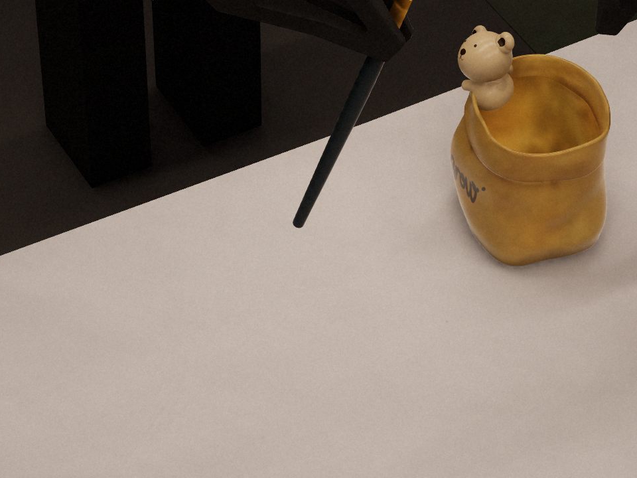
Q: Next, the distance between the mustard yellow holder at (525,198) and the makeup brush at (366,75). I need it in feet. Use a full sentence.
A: The mustard yellow holder at (525,198) and the makeup brush at (366,75) sit about 0.6 feet from each other.
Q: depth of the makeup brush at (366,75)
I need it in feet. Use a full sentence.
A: From where the picture was taken, the makeup brush at (366,75) is about 3.7 feet away.
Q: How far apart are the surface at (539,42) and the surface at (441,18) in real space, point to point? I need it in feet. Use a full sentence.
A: The distance from the surface at (539,42) to the surface at (441,18) is 1.3 feet.
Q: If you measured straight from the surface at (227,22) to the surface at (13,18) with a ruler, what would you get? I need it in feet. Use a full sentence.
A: The vector from the surface at (227,22) to the surface at (13,18) has a length of 0.8 feet.
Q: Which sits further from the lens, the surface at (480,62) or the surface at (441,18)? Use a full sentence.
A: Measured from the camera, the farther of the surface at (441,18) and the surface at (480,62) is the surface at (441,18).
